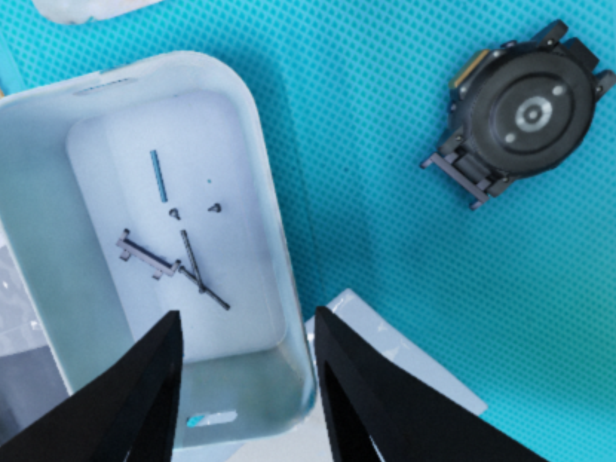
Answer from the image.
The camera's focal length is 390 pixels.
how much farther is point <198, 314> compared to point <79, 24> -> 4.0 cm
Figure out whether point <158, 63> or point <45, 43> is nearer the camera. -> Point <158, 63>
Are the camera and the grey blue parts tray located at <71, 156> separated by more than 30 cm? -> No
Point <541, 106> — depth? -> 14.3 cm
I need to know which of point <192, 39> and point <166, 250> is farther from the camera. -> Point <166, 250>
